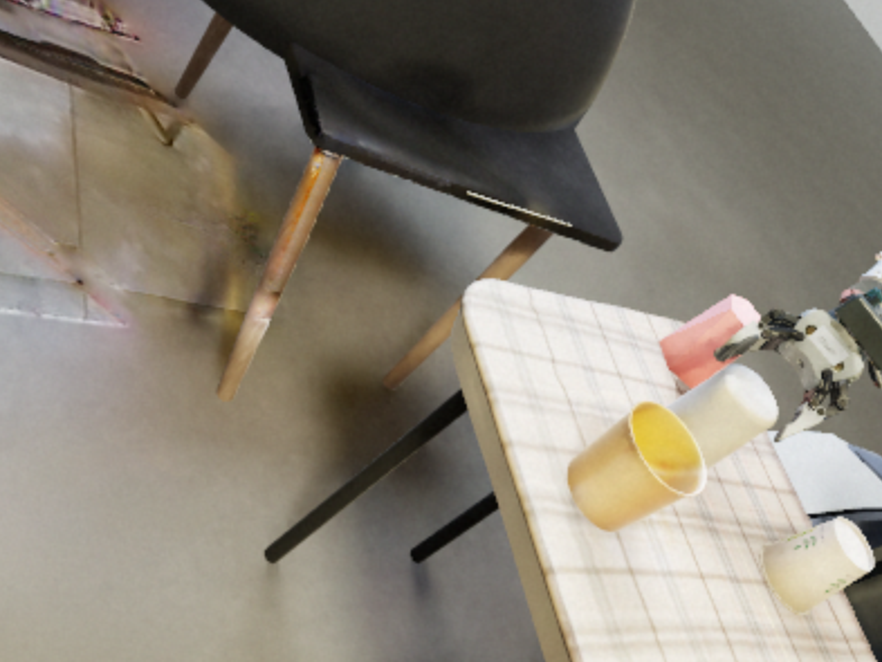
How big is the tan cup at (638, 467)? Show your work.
True span ~ 11.8 cm
Opposite edges: (579, 507), (690, 433)
Apparent span = sqrt((690 - 579)**2 + (507 - 433)**2) = 133 px
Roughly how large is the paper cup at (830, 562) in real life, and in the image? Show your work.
True span ~ 10.3 cm
Opposite edges: (767, 585), (870, 549)
Apparent span = sqrt((870 - 767)**2 + (585 - 549)**2) = 109 px
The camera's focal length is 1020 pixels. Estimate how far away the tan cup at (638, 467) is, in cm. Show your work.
Distance from the camera = focal length * true span / apparent span = 1020 * 11.8 / 133 = 90.5 cm
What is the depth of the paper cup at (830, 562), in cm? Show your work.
Distance from the camera = focal length * true span / apparent span = 1020 * 10.3 / 109 = 96.4 cm
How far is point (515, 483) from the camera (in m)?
0.865
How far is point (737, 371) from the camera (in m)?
0.986
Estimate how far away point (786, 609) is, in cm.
97.5
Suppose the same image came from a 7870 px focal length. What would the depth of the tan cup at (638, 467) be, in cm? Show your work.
Distance from the camera = focal length * true span / apparent span = 7870 * 11.8 / 133 = 698.2 cm
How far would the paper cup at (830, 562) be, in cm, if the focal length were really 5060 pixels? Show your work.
Distance from the camera = focal length * true span / apparent span = 5060 * 10.3 / 109 = 478.1 cm
